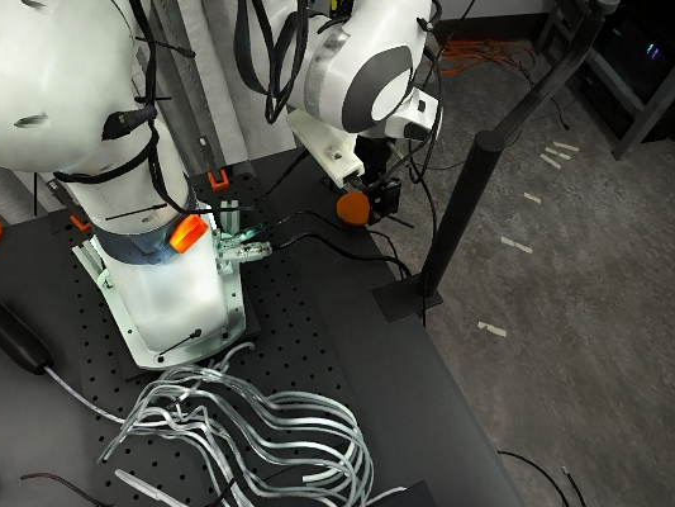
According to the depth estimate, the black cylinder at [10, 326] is 0.6 metres from the camera.
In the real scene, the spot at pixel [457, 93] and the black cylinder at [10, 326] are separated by 2.2 metres, point to point.
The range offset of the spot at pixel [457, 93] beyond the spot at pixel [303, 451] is 1.8 metres.
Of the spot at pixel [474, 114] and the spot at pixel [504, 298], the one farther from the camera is the spot at pixel [474, 114].
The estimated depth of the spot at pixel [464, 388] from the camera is 1.5 metres.
